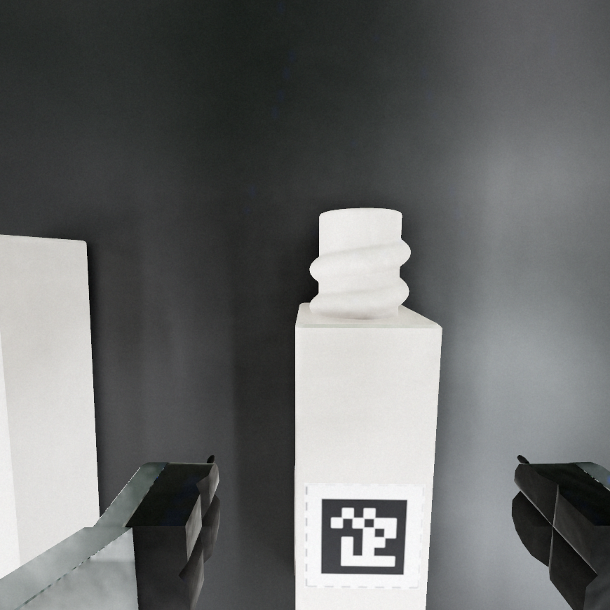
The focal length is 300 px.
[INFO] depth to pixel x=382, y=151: 88 millimeters
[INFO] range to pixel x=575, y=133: 86 millimeters
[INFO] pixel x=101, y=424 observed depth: 103 millimeters
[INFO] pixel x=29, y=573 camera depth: 41 millimeters
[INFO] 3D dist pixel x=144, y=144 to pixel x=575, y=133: 127 millimeters
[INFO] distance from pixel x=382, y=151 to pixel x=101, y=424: 127 millimeters
